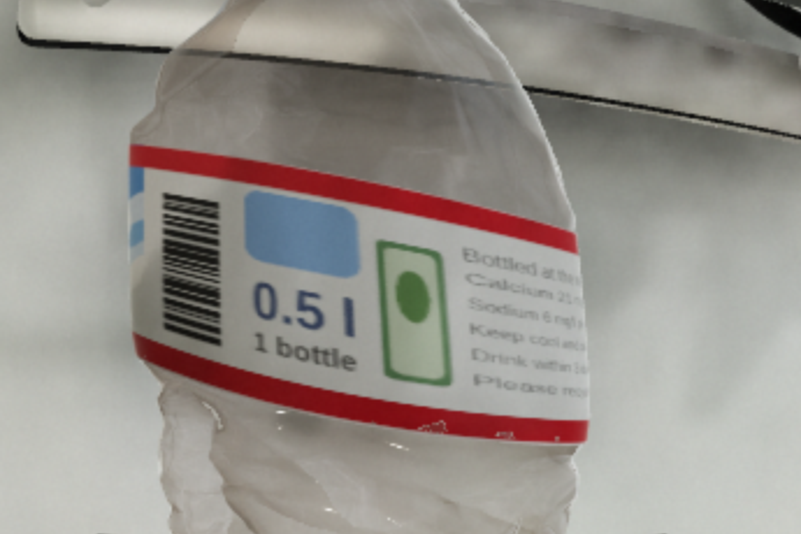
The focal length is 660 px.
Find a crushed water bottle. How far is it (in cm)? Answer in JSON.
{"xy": [402, 293], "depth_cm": 9.7}
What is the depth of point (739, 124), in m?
0.127
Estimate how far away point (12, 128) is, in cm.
14.9
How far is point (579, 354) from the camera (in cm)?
10.6
